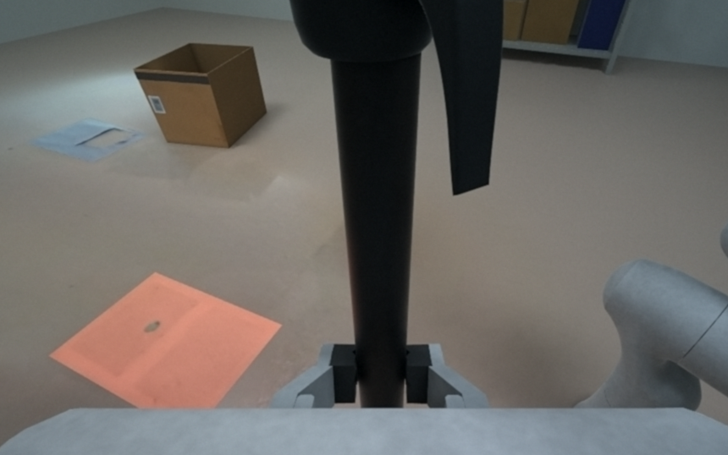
What's the depth of the black stand at (x=372, y=30) in this frame? A rough figure will do. Answer: Roughly 7 centimeters.
I want to know how far the spot at (x=69, y=281) is from the camera. A rough figure will do. Answer: Looks like 108 centimeters.
Camera distance of the brown cardboard box at (x=206, y=100)? A rough figure will do. Answer: It's 154 centimeters away.
Along the viewing direction, how far away is the spot at (x=109, y=163)? A rough figure will do. Answer: Looks like 158 centimeters.
